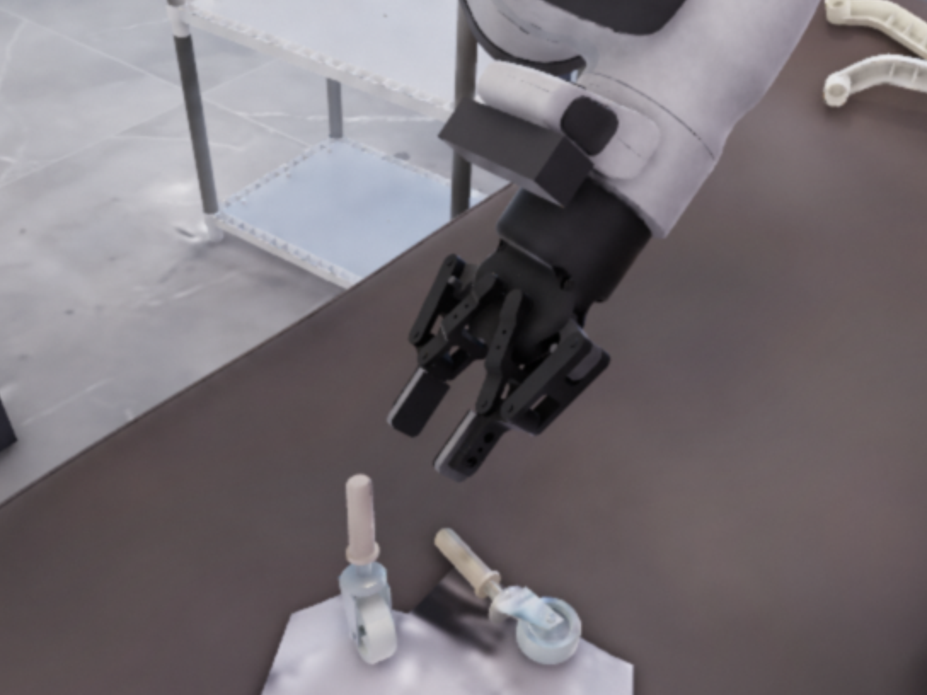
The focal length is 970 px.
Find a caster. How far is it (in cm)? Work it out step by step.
Position in the image: (558, 626)
Edge pixels: (442, 530), (572, 654)
Apparent size = √((572 - 442)² + (654 - 530)²) = 180 px
Physical size ≈ 11.5 cm
Distance from the camera = focal length × physical size / apparent size = 970 × 11.5 / 180 = 62.0 cm
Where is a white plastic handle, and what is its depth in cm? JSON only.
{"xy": [897, 75], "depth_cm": 108.8}
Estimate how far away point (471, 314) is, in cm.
53.9
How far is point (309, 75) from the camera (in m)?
1.814
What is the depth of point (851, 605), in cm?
65.9
